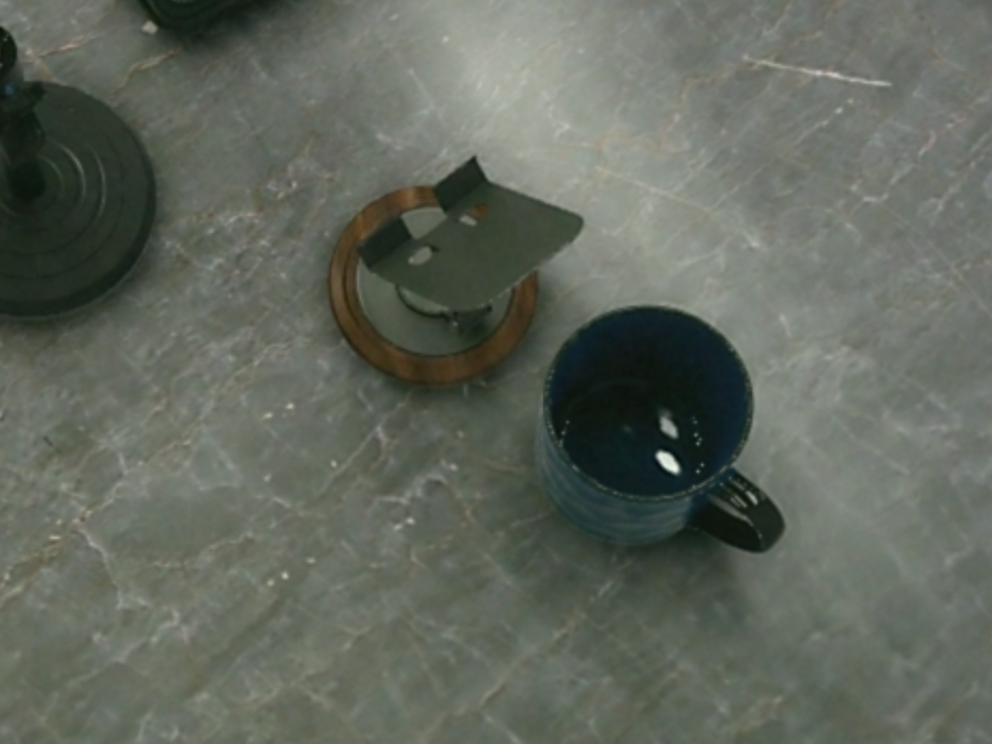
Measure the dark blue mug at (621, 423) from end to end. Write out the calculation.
Physical size ≈ 9.0 cm
Opposite edges: (539, 418), (750, 432)
Size in the image = √((750 − 539)² + (432 − 418)²) = 211 px
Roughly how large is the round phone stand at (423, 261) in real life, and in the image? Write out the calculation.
Physical size ≈ 9.4 cm
Opposite edges: (352, 220), (531, 324)
Size in the image = √((531 − 352)² + (324 − 220)²) = 207 px
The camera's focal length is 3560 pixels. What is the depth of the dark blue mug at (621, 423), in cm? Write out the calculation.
Distance = focal length × physical size ÷ size in the image = 3560 × 9.0 ÷ 211 = 151.8 cm
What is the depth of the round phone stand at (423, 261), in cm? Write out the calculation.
Distance = focal length × physical size ÷ size in the image = 3560 × 9.4 ÷ 207 = 161.7 cm
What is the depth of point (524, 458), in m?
1.591
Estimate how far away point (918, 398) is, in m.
1.605
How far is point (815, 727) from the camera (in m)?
1.556
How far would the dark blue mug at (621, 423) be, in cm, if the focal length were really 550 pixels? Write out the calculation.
Distance = focal length × physical size ÷ size in the image = 550 × 9.0 ÷ 211 = 23.5 cm
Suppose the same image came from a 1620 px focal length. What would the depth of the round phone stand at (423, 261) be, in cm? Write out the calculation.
Distance = focal length × physical size ÷ size in the image = 1620 × 9.4 ÷ 207 = 73.6 cm
